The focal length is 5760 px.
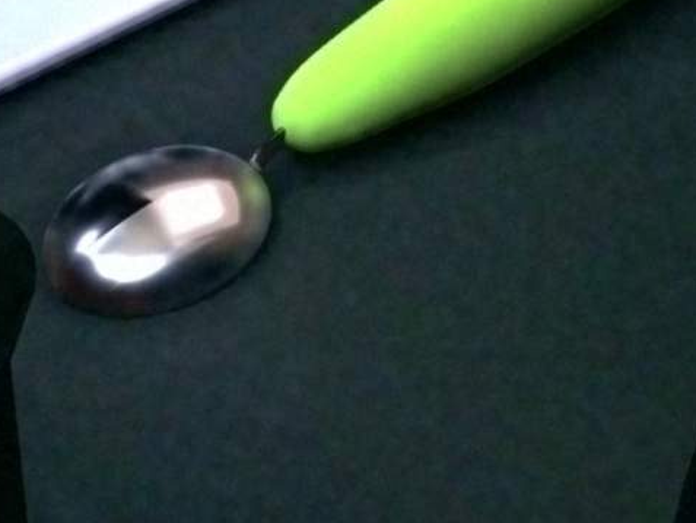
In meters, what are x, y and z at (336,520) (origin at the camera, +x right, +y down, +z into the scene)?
(-0.002, 0.042, 0.926)

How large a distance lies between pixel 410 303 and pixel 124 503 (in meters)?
0.064

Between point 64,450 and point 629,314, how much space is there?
96 millimetres

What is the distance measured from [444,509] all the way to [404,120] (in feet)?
0.304

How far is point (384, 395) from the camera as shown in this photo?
947 mm

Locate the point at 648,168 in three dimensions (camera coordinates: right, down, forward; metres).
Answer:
(0.051, -0.016, 0.983)

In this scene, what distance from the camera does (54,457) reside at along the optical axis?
944mm

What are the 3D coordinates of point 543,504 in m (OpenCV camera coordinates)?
(0.031, 0.039, 0.924)

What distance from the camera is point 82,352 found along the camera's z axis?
96.2 cm

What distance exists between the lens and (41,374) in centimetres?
95.9

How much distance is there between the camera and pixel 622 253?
0.967 m

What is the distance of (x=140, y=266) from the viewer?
0.967 meters

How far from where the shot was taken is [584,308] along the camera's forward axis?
0.958 meters

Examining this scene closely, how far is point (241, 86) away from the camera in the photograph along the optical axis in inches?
39.76

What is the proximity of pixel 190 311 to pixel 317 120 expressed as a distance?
43mm

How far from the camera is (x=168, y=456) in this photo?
3.088ft
